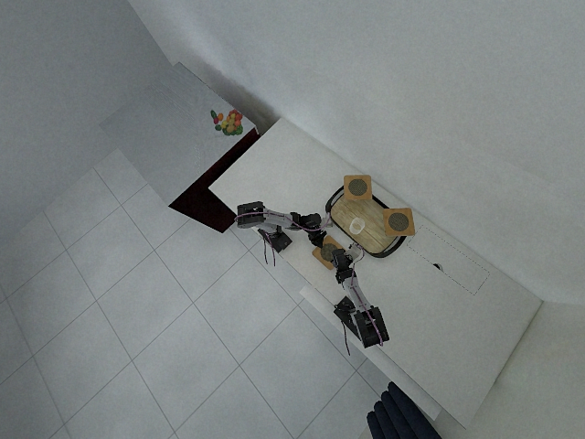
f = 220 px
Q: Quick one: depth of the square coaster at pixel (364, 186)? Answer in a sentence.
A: The square coaster at pixel (364, 186) lies at roughly 1.20 metres from the camera.
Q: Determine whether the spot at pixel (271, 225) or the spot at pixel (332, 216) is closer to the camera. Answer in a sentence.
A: The spot at pixel (271, 225) and the spot at pixel (332, 216) differ in depth, and the closer of them is the spot at pixel (271, 225).
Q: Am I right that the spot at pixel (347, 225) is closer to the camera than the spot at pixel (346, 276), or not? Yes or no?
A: No
